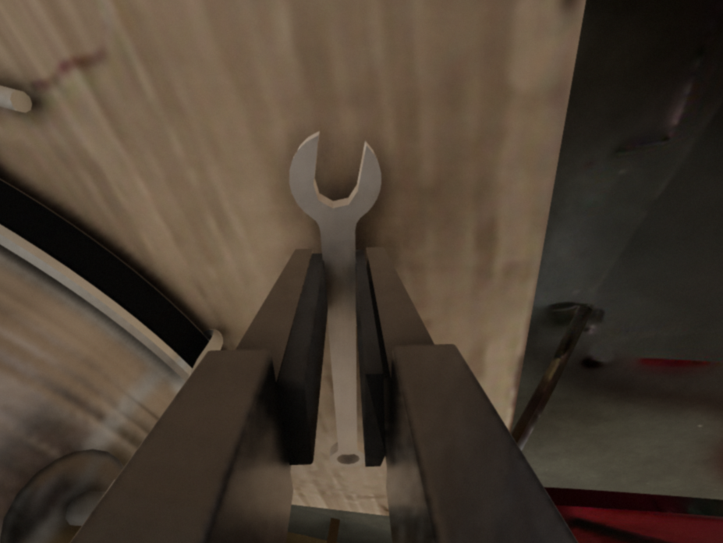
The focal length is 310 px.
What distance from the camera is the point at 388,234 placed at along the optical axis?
8.4 centimetres

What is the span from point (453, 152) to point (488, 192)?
0.042ft

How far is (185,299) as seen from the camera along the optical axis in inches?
4.30

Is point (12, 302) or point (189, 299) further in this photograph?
point (189, 299)

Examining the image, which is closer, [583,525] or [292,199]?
[292,199]

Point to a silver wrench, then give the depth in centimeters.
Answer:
(342,307), 7.6 centimeters

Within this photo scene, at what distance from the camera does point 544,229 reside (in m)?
0.078

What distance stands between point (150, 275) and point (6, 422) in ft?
0.166

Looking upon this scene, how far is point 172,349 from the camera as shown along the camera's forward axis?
101 millimetres

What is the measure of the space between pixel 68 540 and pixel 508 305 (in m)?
0.124

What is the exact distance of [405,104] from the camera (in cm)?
6.7

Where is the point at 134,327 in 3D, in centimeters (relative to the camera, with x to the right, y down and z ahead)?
(-6.9, 1.7, 9.3)

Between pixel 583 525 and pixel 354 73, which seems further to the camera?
pixel 583 525

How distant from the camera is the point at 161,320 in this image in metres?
0.100

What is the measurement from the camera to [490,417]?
0.079ft

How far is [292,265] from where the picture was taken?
6.4 centimetres

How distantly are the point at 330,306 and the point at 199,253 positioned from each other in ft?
0.165

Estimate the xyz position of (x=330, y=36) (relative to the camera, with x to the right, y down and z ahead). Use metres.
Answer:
(-0.006, -0.046, 0.062)
